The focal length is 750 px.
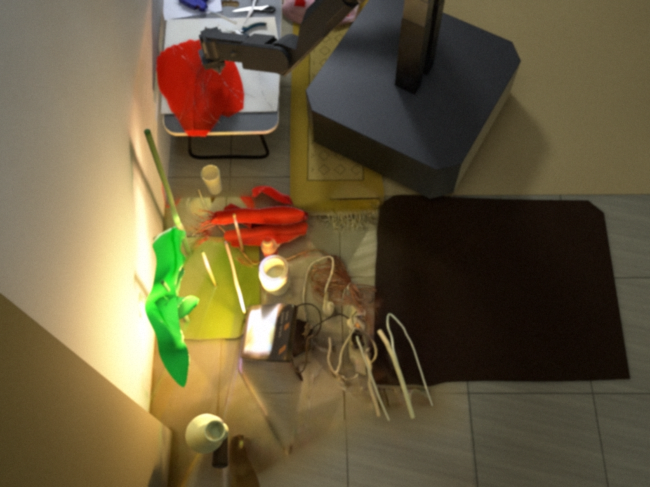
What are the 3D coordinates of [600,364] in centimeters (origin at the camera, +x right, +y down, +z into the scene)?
(90.0, 39.6, 244.7)

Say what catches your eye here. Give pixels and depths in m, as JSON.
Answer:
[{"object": "red petal", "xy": [176, 72], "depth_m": 2.632}, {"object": "fringed red roll", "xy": [280, 217], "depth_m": 2.600}, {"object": "dark cable", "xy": [306, 331], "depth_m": 2.412}, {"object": "black box", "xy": [273, 340], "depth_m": 2.397}]

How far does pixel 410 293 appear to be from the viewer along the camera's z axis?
256.0 centimetres

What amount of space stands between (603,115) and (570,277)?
69.1cm

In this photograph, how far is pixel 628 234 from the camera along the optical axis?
2.637 meters

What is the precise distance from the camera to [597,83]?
2.890m

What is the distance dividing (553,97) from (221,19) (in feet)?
4.225

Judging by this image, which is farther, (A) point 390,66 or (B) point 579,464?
(A) point 390,66

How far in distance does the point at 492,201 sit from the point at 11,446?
189.9cm

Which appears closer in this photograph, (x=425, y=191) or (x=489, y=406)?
(x=489, y=406)

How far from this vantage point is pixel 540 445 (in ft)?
7.728

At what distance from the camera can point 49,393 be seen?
1.397m

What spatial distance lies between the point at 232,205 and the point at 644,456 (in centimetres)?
158.7

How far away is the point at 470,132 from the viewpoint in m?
2.542

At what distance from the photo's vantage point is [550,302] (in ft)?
8.321

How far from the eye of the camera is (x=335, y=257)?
2.608 meters

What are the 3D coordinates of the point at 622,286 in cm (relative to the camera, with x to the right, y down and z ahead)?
(101.8, 14.7, 256.1)

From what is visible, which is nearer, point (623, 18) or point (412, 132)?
point (412, 132)
